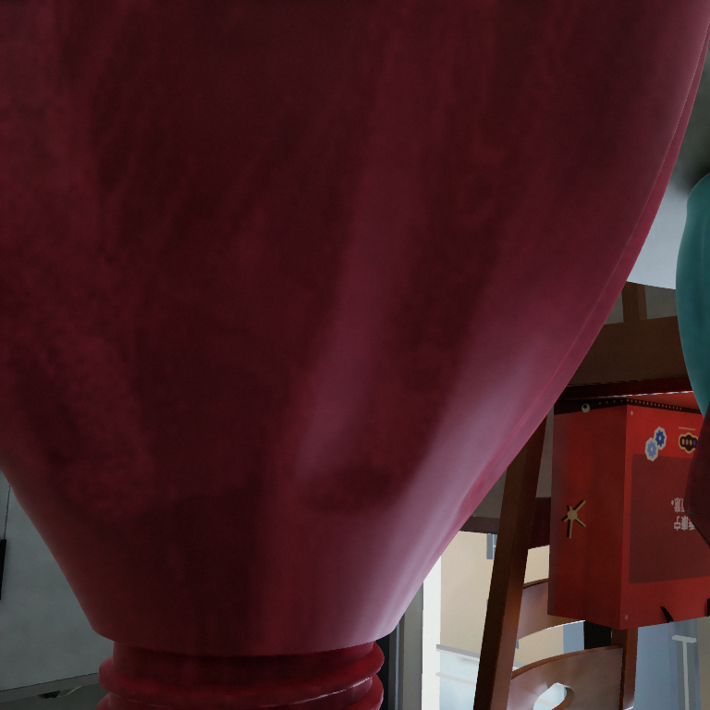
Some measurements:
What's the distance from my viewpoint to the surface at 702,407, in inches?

about 10.4 inches

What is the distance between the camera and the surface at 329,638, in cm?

about 5.7 centimeters

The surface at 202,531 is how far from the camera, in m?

about 0.050 meters

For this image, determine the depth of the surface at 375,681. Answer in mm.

about 68 millimeters

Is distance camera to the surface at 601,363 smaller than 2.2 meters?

yes

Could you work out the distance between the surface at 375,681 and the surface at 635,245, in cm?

about 4.7 centimeters

